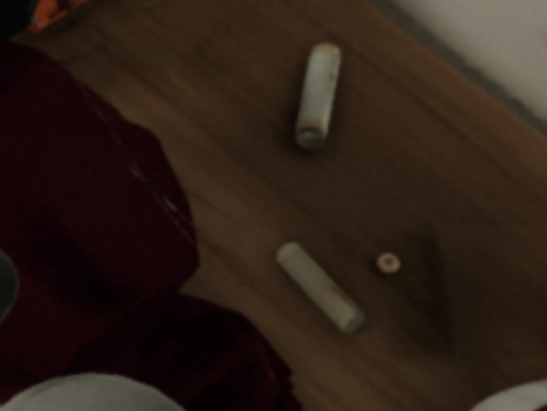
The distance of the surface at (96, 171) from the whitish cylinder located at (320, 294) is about 0.12 m.
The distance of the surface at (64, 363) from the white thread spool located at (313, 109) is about 0.23 m.
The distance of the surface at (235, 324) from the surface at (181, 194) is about 0.08 m.
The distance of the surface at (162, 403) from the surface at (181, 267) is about 0.72 m.
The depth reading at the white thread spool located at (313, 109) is 2.03 m.
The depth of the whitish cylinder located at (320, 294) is 1.96 m.
